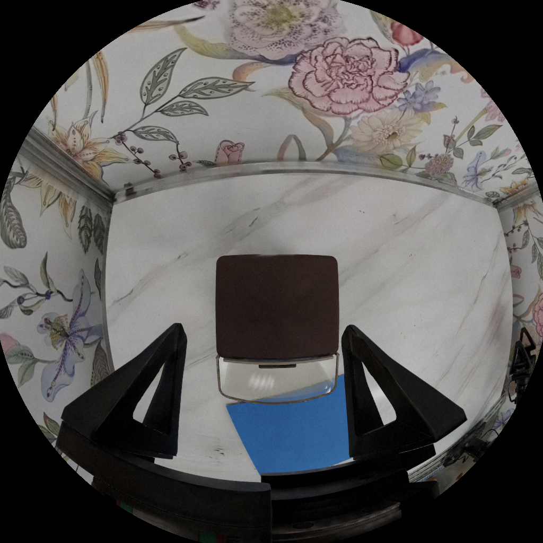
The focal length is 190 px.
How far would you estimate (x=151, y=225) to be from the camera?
258 mm

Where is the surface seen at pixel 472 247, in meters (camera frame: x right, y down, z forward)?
(0.481, -0.058, 0.278)

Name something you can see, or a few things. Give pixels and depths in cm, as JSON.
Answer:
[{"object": "brown metronome", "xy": [271, 291], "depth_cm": 5.0}]

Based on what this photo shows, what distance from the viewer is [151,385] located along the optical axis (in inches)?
8.80

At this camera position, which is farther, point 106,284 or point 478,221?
point 478,221

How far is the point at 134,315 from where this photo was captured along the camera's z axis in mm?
238

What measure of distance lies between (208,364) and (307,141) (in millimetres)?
367

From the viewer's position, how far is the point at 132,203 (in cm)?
26.2

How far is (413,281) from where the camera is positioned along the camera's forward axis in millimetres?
260

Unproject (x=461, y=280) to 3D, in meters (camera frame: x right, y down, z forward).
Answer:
(0.399, 0.019, 0.265)

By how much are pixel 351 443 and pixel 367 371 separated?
0.21 m

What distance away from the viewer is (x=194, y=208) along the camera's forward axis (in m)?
0.26

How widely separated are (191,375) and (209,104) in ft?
1.20

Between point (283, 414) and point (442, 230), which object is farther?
point (442, 230)

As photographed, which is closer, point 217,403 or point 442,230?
point 217,403

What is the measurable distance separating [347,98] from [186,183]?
289 mm

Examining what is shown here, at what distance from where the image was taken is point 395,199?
0.917ft

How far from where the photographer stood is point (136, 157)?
0.23m
